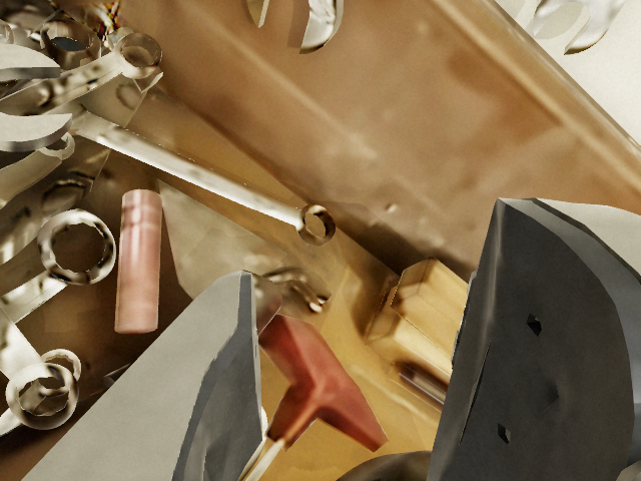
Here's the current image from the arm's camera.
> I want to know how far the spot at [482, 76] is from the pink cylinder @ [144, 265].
About 17.9cm, straight-line.
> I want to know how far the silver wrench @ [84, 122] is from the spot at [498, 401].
About 24.8cm, straight-line.
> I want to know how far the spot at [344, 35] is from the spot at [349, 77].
About 2.2cm, straight-line.
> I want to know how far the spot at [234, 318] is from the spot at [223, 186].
About 22.7cm, straight-line.
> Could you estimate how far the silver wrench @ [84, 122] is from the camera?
Looks like 25.2cm.
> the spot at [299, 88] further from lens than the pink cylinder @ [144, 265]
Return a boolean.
true
